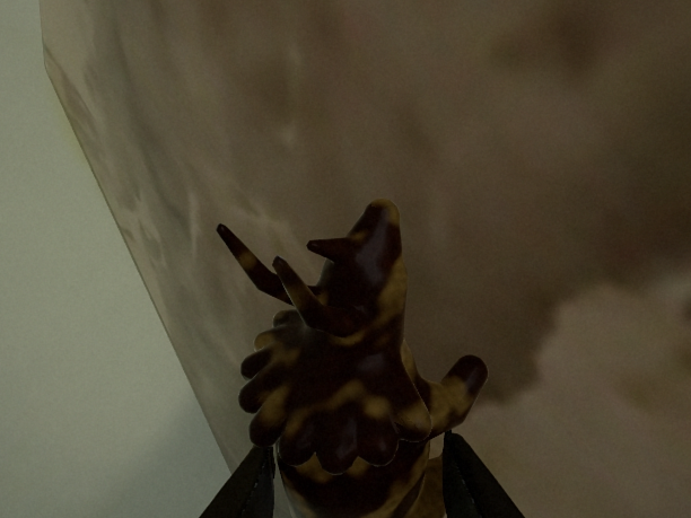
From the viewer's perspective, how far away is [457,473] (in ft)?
0.247

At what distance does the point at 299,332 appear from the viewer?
0.080 m

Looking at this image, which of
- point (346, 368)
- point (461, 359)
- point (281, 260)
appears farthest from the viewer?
point (461, 359)

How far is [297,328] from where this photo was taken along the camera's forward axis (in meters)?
0.082

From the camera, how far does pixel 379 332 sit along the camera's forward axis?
69 millimetres

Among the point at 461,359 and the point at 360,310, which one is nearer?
the point at 360,310

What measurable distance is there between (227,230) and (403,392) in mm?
43

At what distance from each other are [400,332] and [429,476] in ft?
0.159

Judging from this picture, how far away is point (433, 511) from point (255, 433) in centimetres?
5.4

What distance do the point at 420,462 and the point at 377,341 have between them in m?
0.033

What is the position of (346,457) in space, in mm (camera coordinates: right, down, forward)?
(0, 34, 60)

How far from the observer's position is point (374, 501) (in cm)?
7.4

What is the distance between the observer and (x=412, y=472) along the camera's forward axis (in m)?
0.078

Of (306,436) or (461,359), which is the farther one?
(461,359)

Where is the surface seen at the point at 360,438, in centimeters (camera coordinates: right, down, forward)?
(0.3, 3.1, 6.2)

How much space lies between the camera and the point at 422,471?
8.2 cm

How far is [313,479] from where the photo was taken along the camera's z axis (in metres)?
0.075
